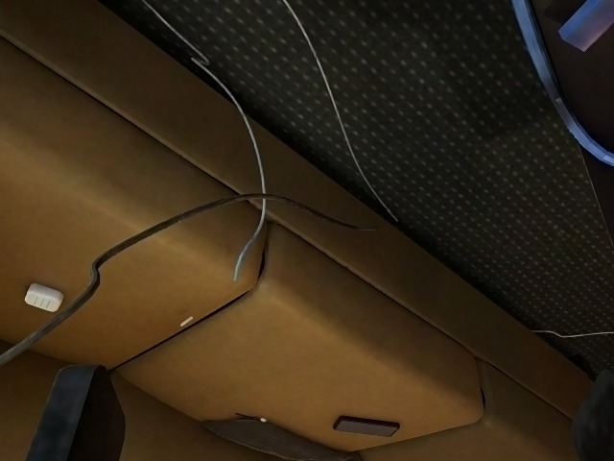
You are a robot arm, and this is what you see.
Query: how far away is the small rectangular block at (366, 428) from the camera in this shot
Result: 1125 millimetres
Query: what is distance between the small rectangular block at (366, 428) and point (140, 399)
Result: 466 millimetres
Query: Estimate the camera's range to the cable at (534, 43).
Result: 240 millimetres
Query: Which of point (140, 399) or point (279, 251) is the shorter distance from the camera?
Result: Point (279, 251)
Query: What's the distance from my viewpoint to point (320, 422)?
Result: 1137 millimetres
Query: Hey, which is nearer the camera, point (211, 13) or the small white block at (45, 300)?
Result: The small white block at (45, 300)
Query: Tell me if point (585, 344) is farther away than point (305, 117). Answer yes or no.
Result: Yes
